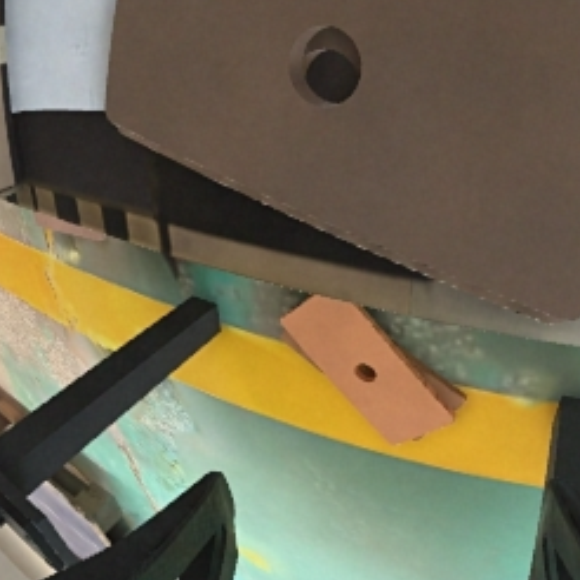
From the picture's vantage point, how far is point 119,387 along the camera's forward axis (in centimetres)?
50.6

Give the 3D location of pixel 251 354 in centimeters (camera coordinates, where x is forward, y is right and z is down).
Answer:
(64.9, -5.2, 8.5)

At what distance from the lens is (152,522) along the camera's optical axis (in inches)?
3.45

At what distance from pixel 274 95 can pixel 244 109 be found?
0.014 meters

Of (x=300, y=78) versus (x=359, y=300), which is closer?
(x=300, y=78)

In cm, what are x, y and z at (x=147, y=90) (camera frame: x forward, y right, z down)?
(18.0, -6.0, -7.5)

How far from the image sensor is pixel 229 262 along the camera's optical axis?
0.226m

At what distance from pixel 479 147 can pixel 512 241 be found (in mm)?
30

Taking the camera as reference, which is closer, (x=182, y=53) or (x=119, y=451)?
(x=182, y=53)

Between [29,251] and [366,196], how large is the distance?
90.8 centimetres

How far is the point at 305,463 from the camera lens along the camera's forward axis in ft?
2.338

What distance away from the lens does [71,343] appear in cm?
94.1

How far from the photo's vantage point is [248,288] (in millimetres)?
594

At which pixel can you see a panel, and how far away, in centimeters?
(505, 194), 12.8 centimeters

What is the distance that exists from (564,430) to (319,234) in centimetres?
35.8

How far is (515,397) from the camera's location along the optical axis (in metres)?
0.478

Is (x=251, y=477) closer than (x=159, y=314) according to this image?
No

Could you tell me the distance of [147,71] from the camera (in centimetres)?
17.6
